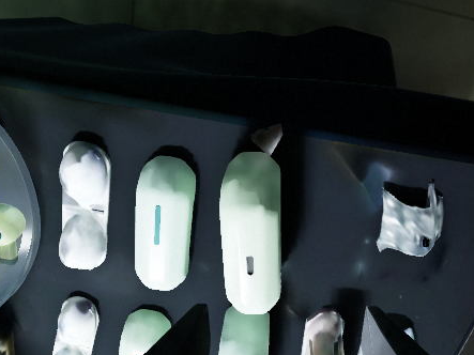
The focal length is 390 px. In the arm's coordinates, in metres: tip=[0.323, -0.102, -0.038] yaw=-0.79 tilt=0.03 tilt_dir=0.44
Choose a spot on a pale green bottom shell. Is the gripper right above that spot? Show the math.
Pale green bottom shell: pixel (244, 257)
Where the gripper would land: (284, 217)
Offset right in the image ≈ -0.014 m
Offset up in the image ≈ 0.001 m
Image right, in the arm's axes = (cos(yaw), sin(yaw)) = (cos(-0.79), sin(-0.79)) = (0.704, -0.710)
Image up, in the arm's axes = (-sin(yaw), cos(yaw)) = (0.710, 0.704)
Move = offset right × image right + offset up × image up = -0.014 × (0.704, -0.710) + 0.001 × (0.710, 0.704) = (-0.009, 0.011) m
Target = tip + move = (0.323, -0.102) + (-0.009, 0.011) = (0.314, -0.091) m
Distance to move = √((-0.009)² + 0.011²) = 0.014 m
Lined up (within 0.02 m)? 0.014 < 0.02, so yes
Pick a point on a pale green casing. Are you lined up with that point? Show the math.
Pale green casing: pixel (157, 207)
Where the gripper would land: (284, 217)
Offset right in the image ≈ -0.046 m
Offset up in the image ≈ 0.012 m
Image right, in the arm's axes = (cos(yaw), sin(yaw)) = (cos(-0.79), sin(-0.79)) = (0.704, -0.710)
Image up, in the arm's axes = (-sin(yaw), cos(yaw)) = (0.710, 0.704)
Move = offset right × image right + offset up × image up = -0.046 × (0.704, -0.710) + 0.012 × (0.710, 0.704) = (-0.024, 0.041) m
Target = tip + move = (0.323, -0.102) + (-0.024, 0.041) = (0.299, -0.061) m
Distance to move = √((-0.024)² + 0.041²) = 0.048 m
Lined up (within 0.02 m)? 0.048 ≥ 0.02, so no
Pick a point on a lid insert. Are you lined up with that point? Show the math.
Lid insert: pixel (81, 167)
Where the gripper would land: (284, 217)
Offset right in the image ≈ -0.072 m
Offset up in the image ≈ 0.025 m
Image right, in the arm's axes = (cos(yaw), sin(yaw)) = (cos(-0.79), sin(-0.79)) = (0.704, -0.710)
Image up, in the arm's axes = (-sin(yaw), cos(yaw)) = (0.710, 0.704)
Move = offset right × image right + offset up × image up = -0.072 × (0.704, -0.710) + 0.025 × (0.710, 0.704) = (-0.033, 0.069) m
Target = tip + move = (0.323, -0.102) + (-0.033, 0.069) = (0.290, -0.033) m
Distance to move = √((-0.033)² + 0.069²) = 0.076 m
Lined up (within 0.02 m)? 0.076 ≥ 0.02, so no
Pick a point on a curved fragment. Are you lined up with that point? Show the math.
Curved fragment: pixel (408, 230)
Where the gripper would land: (284, 217)
Offset right in the image ≈ 0.048 m
Offset up in the image ≈ -0.001 m
Image right, in the arm's axes = (cos(yaw), sin(yaw)) = (cos(-0.79), sin(-0.79)) = (0.704, -0.710)
Image up, in the arm's axes = (-sin(yaw), cos(yaw)) = (0.710, 0.704)
Move = offset right × image right + offset up × image up = 0.048 × (0.704, -0.710) + (-0.001) × (0.710, 0.704) = (0.033, -0.035) m
Target = tip + move = (0.323, -0.102) + (0.033, -0.035) = (0.356, -0.137) m
Distance to move = √(0.033² + (-0.035)²) = 0.048 m
Lined up (within 0.02 m)? 0.048 ≥ 0.02, so no
